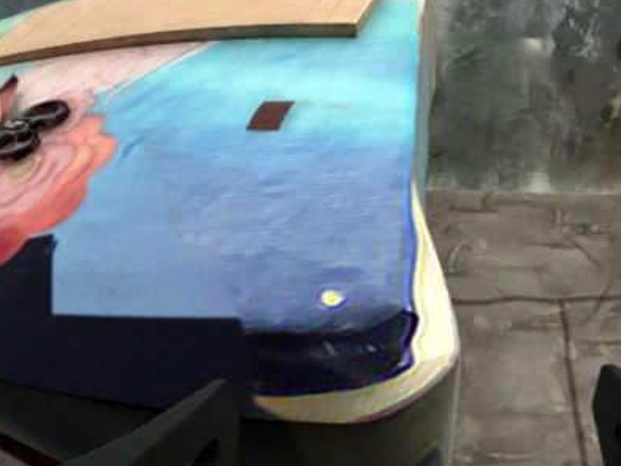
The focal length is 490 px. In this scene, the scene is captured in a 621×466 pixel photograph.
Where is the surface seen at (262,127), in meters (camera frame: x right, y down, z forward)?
(-0.034, -0.070, 0.323)

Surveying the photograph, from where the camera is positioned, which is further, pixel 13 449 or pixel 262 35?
pixel 13 449

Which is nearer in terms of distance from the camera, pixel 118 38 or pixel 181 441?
pixel 181 441

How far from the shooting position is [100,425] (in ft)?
0.774

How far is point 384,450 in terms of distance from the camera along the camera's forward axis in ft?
0.674

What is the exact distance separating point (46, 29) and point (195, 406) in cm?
69.0

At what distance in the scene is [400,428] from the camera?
191mm

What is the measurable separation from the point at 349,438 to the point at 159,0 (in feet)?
1.833

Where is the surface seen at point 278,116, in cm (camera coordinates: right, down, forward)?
(-2.4, -7.9, 32.7)

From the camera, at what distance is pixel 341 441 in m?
0.193

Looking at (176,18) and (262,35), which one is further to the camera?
(176,18)

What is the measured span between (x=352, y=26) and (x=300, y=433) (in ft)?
1.097

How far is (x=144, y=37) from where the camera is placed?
472mm

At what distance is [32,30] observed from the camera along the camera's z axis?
60.8 cm

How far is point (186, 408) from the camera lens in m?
0.096

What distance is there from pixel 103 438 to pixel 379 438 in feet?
0.558

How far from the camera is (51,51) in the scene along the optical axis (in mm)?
526
